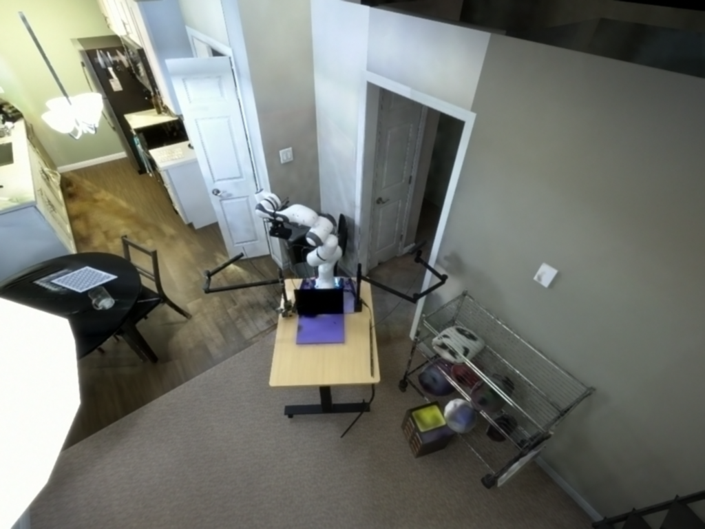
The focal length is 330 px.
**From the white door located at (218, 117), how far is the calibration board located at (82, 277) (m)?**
1.69

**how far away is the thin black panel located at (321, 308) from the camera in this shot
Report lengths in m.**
2.35

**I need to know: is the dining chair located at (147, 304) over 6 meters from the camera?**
Nope

